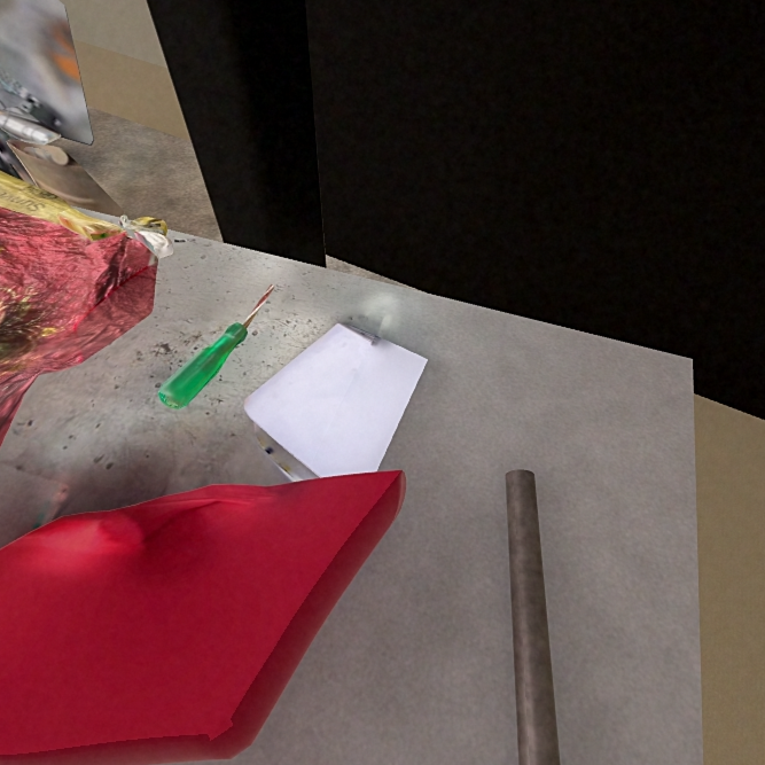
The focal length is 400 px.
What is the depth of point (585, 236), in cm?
135.2
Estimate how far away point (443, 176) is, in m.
1.403
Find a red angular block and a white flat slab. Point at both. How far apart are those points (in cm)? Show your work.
Red angular block: pixel (250, 582), depth: about 20.9 cm
White flat slab: pixel (320, 393), depth: about 33.6 cm
Difference in the image plane: about 10.9 cm
Depth difference = 33.6 - 20.9 = 12.7 cm
Distance = sqrt(difference in the image plane^2 + depth difference^2) = sqrt(10.9^2 + 12.7^2) = 16.7 cm
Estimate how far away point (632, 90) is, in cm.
103.0
